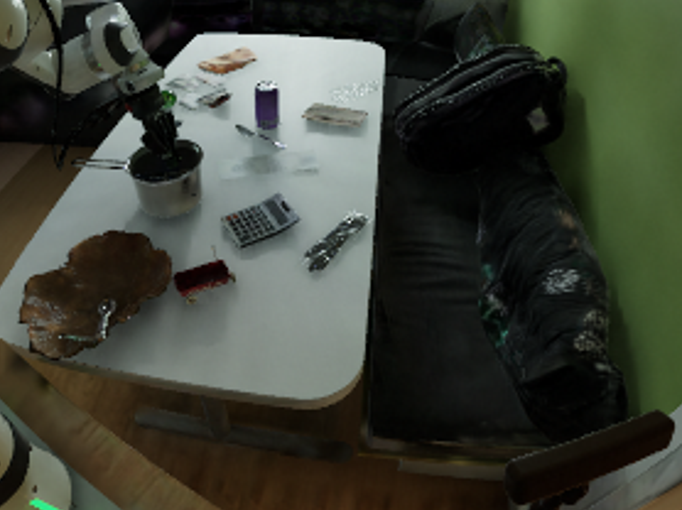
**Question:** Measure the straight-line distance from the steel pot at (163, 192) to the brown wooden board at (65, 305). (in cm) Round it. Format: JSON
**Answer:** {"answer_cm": 30}

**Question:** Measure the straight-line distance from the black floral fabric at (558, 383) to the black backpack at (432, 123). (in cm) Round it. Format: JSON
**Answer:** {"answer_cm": 84}

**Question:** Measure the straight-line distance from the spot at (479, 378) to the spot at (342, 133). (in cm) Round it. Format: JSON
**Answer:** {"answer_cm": 72}

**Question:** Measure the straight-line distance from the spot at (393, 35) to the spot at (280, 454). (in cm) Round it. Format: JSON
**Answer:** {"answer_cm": 198}

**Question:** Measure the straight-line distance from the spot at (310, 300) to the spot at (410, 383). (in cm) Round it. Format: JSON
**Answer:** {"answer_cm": 31}

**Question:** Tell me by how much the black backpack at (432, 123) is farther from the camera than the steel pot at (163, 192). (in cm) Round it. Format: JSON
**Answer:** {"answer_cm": 44}

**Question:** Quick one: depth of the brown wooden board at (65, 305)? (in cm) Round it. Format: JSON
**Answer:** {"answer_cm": 82}

